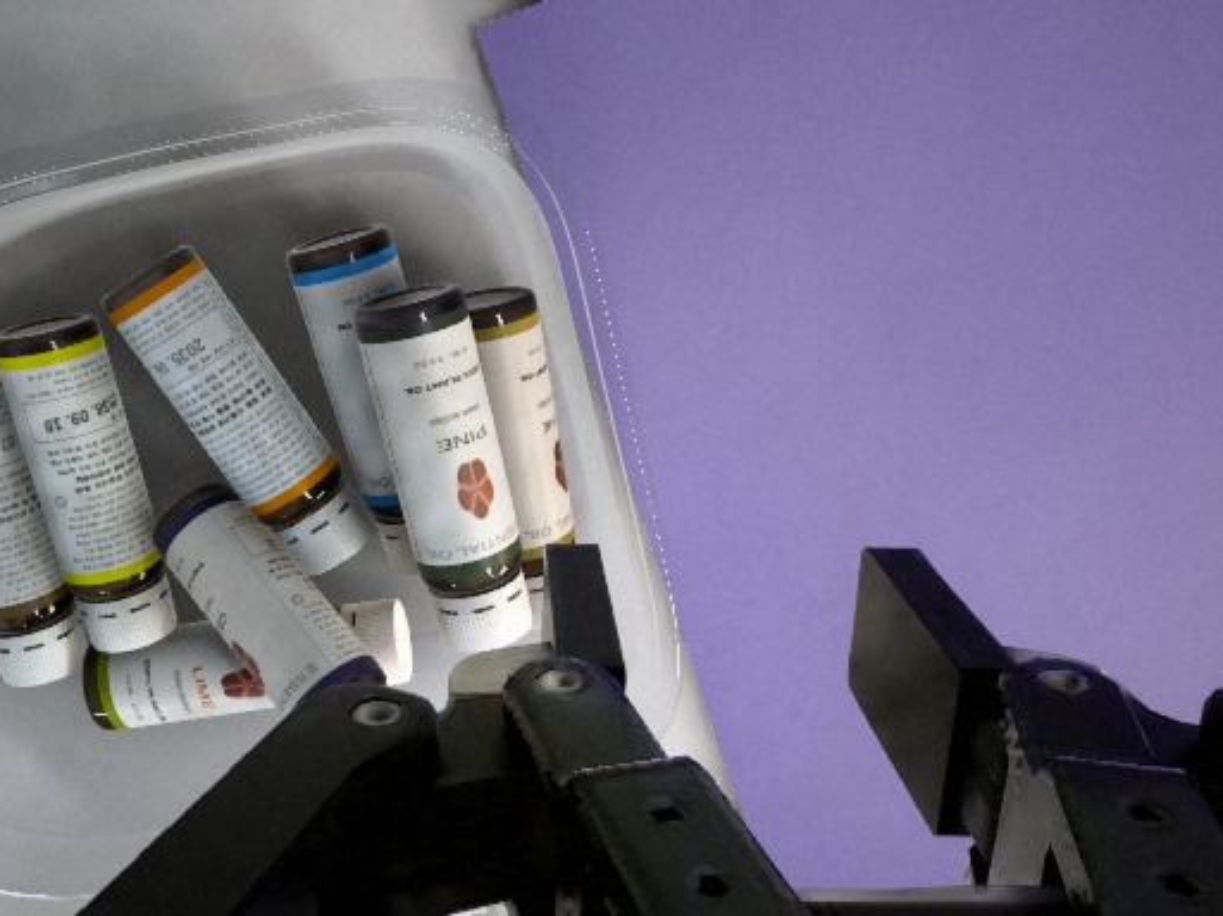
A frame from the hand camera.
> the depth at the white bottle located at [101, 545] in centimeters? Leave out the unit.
28.5
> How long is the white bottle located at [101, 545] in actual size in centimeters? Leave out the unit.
6.6
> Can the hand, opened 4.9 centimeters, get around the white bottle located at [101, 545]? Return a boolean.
true
